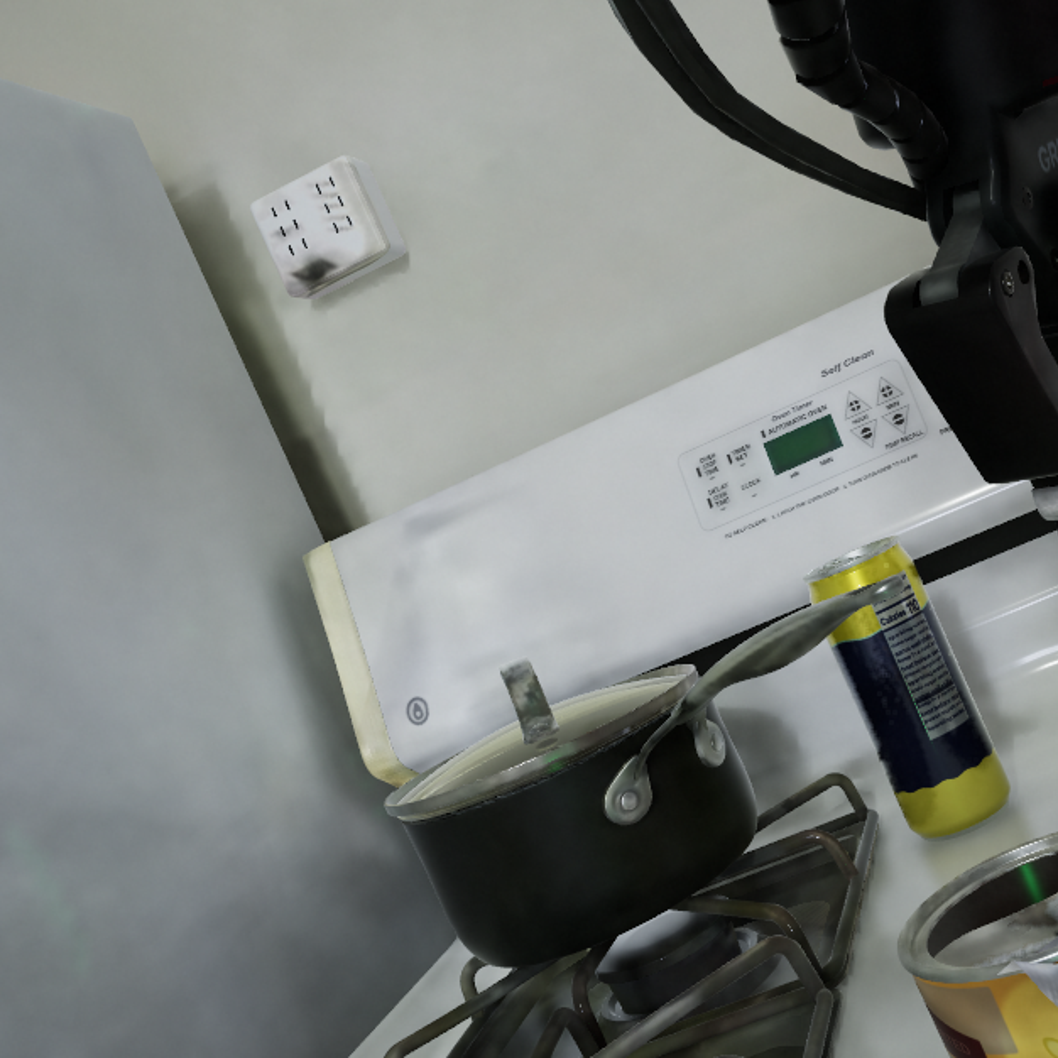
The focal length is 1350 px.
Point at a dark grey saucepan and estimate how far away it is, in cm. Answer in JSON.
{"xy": [518, 859], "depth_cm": 60.5}
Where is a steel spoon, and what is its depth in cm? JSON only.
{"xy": [1041, 916], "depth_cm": 39.3}
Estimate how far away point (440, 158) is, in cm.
105.6
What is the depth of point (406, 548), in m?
0.862
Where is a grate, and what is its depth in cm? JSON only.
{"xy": [558, 1021], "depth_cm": 54.7}
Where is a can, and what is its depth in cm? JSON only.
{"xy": [913, 661], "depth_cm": 66.7}
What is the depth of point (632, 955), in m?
0.666
